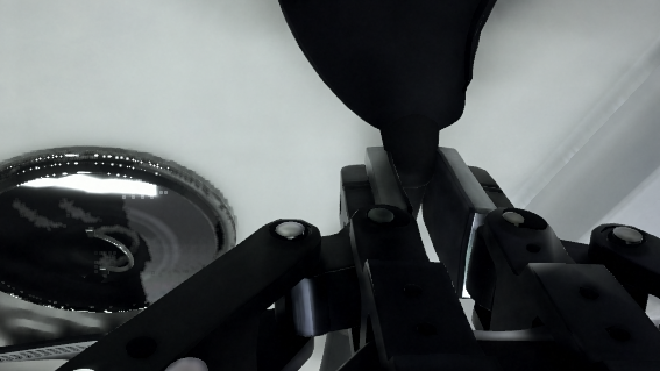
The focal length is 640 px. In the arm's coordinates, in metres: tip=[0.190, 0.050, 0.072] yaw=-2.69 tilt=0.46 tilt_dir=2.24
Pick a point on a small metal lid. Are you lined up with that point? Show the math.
Small metal lid: at (144, 230)
Going straight down, the gripper lands at: (378, 91)
Offset right in the image ≈ -0.078 m
Offset up in the image ≈ -0.055 m
Image right, in the arm's axes = (cos(yaw), sin(yaw)) = (cos(-2.69), sin(-2.69)) = (-0.900, -0.436)
Image up, in the arm's axes = (-sin(yaw), cos(yaw)) = (0.436, -0.900)
Move = offset right × image right + offset up × image up = -0.078 × (-0.900, -0.436) + (-0.055) × (0.436, -0.900) = (0.046, 0.084) m
New position = tip + move = (0.190, 0.050) + (0.046, 0.084) = (0.236, 0.134) m
Distance to move = √(0.046² + 0.084²) = 0.096 m
Lined up (within 0.02 m)? 0.096 ≥ 0.02, so no
